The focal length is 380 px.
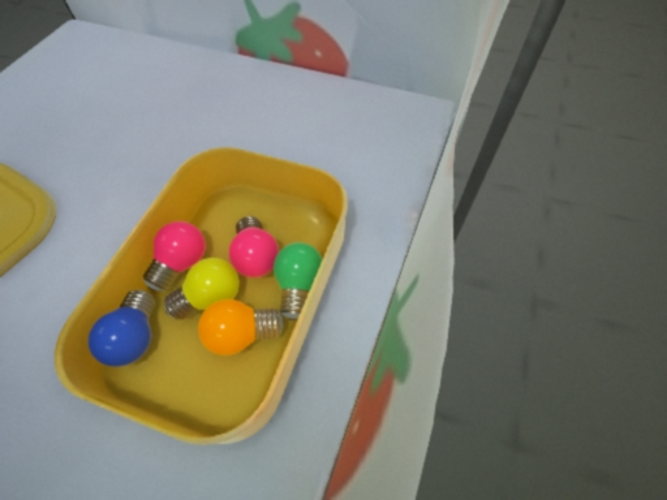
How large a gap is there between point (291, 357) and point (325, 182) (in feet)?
0.53

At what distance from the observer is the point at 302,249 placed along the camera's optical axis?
31.5 cm

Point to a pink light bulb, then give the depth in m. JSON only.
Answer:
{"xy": [186, 241], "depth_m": 0.327}

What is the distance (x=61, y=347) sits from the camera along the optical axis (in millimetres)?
271

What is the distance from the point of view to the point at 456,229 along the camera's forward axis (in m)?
0.77

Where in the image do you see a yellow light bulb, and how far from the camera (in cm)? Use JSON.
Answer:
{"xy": [199, 294], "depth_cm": 30.4}

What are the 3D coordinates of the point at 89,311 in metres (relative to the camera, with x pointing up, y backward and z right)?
(-0.047, -0.294, -0.188)

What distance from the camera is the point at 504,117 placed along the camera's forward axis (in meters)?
0.53

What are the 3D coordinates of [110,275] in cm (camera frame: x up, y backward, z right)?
(-2.0, -30.4, -17.8)

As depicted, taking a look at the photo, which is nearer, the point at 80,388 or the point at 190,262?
the point at 80,388

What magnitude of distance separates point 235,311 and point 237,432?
0.283ft

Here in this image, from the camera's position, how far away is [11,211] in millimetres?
394

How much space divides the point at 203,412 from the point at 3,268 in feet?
0.81

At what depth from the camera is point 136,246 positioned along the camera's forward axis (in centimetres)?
32.4

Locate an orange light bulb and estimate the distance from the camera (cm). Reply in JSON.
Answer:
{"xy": [229, 333], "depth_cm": 28.3}

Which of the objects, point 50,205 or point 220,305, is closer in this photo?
point 220,305

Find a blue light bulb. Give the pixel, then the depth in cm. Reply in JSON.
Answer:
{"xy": [130, 335], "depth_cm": 28.8}

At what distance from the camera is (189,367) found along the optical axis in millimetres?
310

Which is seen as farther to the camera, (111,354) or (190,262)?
(190,262)

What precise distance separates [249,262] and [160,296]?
9.4 cm

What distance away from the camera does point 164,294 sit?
13.54 inches
